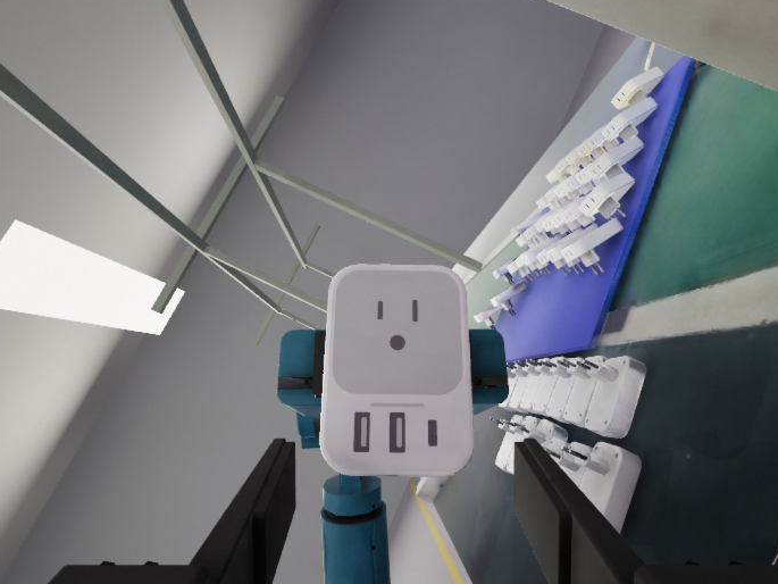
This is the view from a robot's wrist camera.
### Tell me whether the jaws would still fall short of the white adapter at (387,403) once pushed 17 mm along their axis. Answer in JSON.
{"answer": true}

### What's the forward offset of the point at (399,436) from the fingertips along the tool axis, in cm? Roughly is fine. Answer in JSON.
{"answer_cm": 3}

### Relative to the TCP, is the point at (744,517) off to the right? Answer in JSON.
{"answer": true}

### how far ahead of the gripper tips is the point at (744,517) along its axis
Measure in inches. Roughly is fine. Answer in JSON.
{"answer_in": 6}

